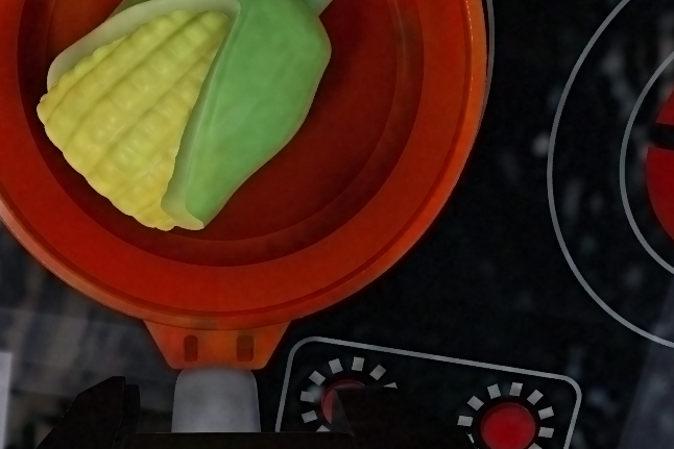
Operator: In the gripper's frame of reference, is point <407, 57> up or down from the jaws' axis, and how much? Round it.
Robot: 7 cm up
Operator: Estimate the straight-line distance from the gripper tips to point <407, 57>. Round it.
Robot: about 8 cm
